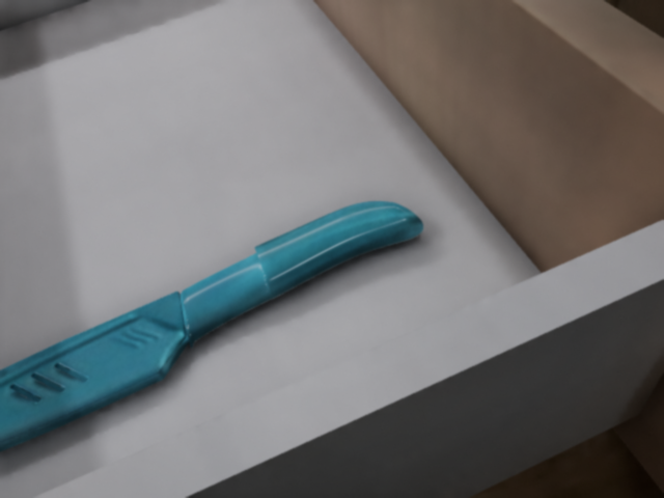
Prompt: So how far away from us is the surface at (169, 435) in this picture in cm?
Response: 18.9 cm

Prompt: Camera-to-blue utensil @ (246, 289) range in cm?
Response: 21.0 cm

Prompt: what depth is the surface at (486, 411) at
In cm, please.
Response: 13.1 cm

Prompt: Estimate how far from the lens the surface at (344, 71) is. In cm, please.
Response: 29.8 cm

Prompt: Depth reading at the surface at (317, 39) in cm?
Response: 31.9 cm

